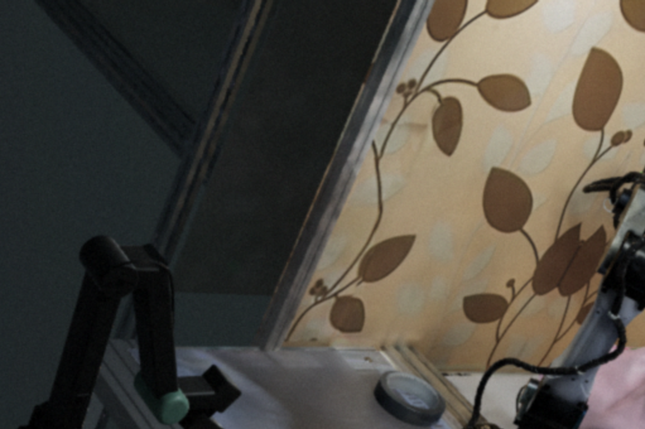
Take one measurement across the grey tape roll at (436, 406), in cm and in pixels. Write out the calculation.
Real size ≈ 10.2 cm
Edges: (377, 382), (441, 415)
Size in the image = √((441 - 377)² + (415 - 382)²) = 72 px
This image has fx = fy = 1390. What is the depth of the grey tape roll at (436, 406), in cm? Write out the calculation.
Depth = focal length × real size / size in the image = 1390 × 10.2 / 72 = 196.9 cm
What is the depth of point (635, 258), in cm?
172.1
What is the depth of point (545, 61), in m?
1.95
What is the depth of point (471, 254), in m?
2.12
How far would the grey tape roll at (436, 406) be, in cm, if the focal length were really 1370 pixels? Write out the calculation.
Depth = focal length × real size / size in the image = 1370 × 10.2 / 72 = 194.1 cm
